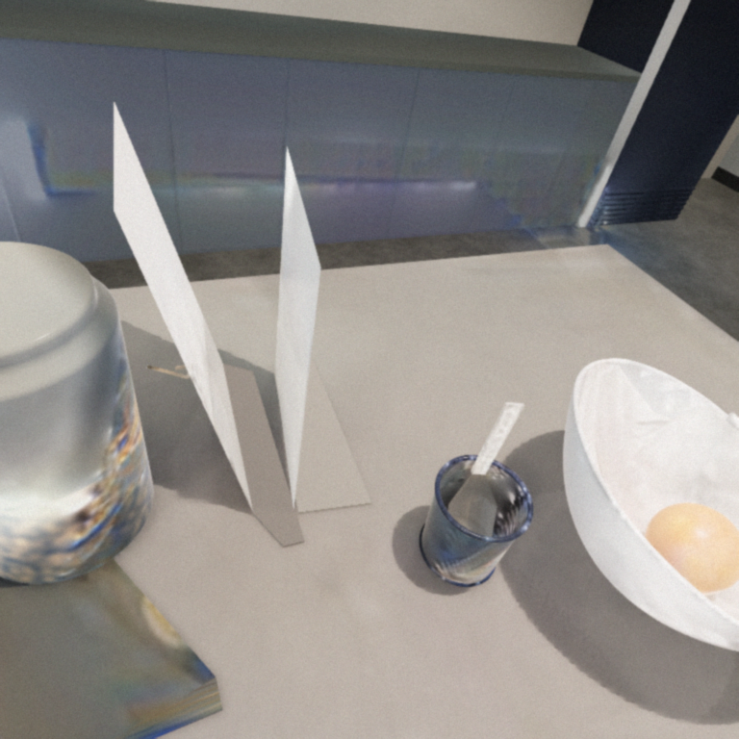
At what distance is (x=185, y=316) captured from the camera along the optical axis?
531mm

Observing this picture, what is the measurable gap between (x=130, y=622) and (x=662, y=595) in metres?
0.447

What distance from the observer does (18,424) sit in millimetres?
338

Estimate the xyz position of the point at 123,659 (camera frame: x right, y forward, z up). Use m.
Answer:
(-0.202, 0.432, -0.239)

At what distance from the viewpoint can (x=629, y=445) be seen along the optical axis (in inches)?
24.66

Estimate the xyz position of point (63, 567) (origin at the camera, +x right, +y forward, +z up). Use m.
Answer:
(-0.265, 0.455, -0.171)

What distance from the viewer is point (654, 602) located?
0.444 meters

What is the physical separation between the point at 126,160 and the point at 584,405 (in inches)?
20.50

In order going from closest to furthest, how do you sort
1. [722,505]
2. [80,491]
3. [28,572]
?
1. [80,491]
2. [28,572]
3. [722,505]

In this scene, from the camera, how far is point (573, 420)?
1.601 feet

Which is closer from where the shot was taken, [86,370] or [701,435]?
[86,370]

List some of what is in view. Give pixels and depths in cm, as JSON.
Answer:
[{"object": "sign stand", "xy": [258, 456], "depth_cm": 60.0}, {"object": "utensil", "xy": [476, 510], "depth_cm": 53.8}, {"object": "white bowl", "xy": [598, 508], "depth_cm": 44.6}]

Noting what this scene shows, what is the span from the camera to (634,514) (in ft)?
1.937

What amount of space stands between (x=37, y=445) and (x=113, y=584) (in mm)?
185

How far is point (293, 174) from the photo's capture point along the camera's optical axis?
473mm

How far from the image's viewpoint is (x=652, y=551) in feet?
1.330

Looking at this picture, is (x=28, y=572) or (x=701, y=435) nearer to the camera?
(x=28, y=572)

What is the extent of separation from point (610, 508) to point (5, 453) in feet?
1.477
